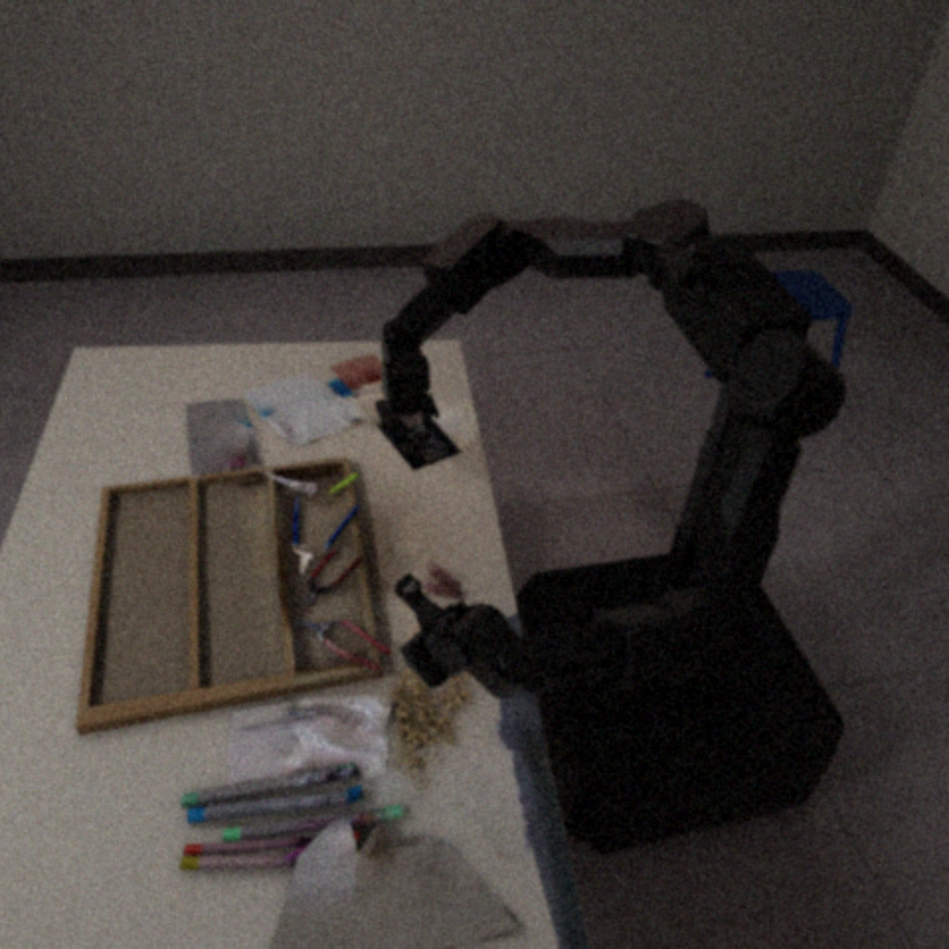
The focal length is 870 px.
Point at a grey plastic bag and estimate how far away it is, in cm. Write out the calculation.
Position in the image: (216, 431)
Edges: (187, 439), (252, 430)
Apparent size = sqrt((252 - 187)**2 + (439 - 430)**2) = 66 px
Real size ~ 11.7 cm
Depth = focal length * real size / apparent size = 870 * 11.7 / 66 = 154.2 cm
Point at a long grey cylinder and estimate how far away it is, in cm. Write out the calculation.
Position in the image: (317, 779)
Edges: (182, 801), (357, 769)
Apparent size = sqrt((357 - 182)**2 + (801 - 769)**2) = 178 px
Real size ~ 21.7 cm
Depth = focal length * real size / apparent size = 870 * 21.7 / 178 = 106.1 cm
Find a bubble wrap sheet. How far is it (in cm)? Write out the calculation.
Position in the image: (307, 724)
Edges: (229, 742), (385, 735)
Apparent size = sqrt((385 - 229)**2 + (742 - 735)**2) = 156 px
Real size ~ 20.7 cm
Depth = focal length * real size / apparent size = 870 * 20.7 / 156 = 115.4 cm
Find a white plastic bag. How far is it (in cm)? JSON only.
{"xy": [305, 408], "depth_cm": 174.0}
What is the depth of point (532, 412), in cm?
298.5
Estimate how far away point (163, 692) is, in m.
1.22
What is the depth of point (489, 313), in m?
3.44
